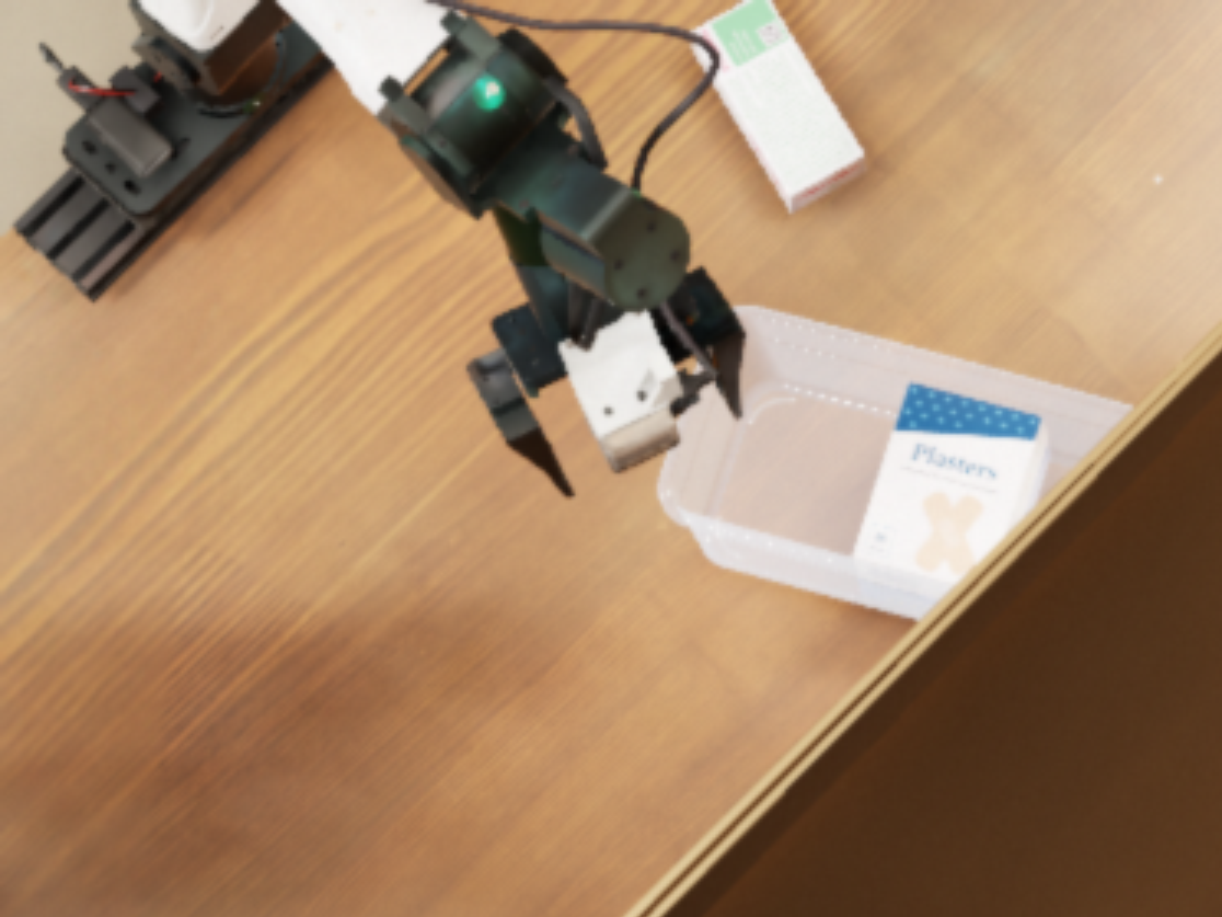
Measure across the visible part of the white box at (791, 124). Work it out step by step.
True size ≈ 12.1 cm
Endpoints: (723, 13), (832, 190)
Apparent size = √((832 − 723)² + (190 − 13)²) = 208 px
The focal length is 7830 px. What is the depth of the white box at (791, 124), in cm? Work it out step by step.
Distance from the camera = focal length × true size / apparent size = 7830 × 12.1 / 208 = 455.5 cm
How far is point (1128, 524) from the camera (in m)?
3.743
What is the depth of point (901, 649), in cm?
362.6
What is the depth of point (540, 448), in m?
4.200
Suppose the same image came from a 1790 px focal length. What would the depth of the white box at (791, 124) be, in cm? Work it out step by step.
Distance from the camera = focal length × true size / apparent size = 1790 × 12.1 / 208 = 104.1 cm
